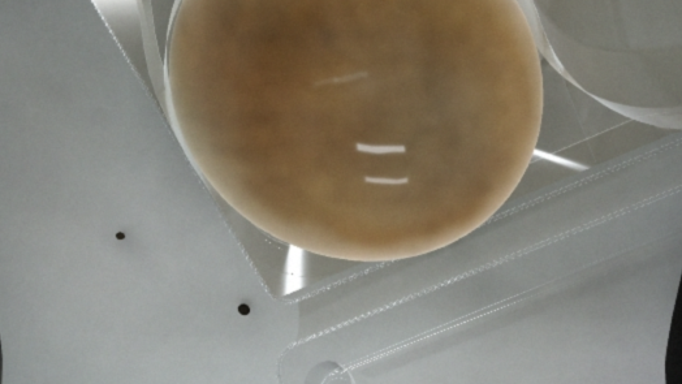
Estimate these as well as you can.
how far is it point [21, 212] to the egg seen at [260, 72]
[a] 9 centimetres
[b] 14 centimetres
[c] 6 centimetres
[a] 9 centimetres
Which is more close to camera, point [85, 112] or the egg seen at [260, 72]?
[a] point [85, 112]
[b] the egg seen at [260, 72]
[b] the egg seen at [260, 72]
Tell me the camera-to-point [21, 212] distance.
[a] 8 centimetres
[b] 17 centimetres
[b] 17 centimetres
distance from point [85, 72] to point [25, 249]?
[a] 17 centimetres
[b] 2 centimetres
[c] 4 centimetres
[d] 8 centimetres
[c] 4 centimetres
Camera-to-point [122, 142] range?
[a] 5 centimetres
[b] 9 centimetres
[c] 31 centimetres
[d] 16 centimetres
[d] 16 centimetres
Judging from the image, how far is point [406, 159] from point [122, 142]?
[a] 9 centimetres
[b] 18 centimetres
[a] 9 centimetres
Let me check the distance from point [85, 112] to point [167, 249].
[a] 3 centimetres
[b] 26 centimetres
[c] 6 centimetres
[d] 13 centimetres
[a] 3 centimetres
